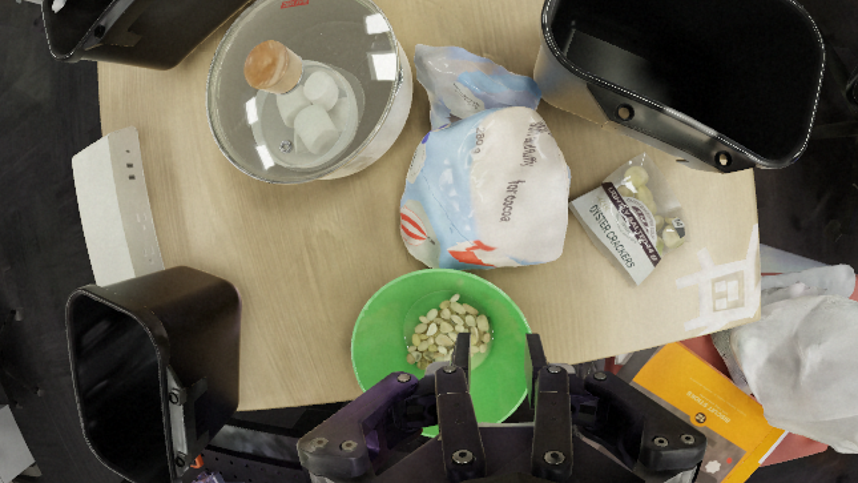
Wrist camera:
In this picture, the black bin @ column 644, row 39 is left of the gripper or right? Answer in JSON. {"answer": "right"}
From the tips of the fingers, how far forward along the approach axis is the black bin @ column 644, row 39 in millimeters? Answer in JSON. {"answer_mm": 204}
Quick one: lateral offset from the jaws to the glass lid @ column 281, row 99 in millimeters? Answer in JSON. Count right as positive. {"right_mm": -157}
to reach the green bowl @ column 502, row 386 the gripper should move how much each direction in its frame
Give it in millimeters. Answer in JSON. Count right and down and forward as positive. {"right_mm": 10, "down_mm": 115, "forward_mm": 151}
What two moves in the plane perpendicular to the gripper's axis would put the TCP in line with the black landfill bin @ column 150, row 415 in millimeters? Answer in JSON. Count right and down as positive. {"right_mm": -384, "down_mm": 161}
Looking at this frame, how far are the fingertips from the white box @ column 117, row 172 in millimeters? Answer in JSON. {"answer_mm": 444}
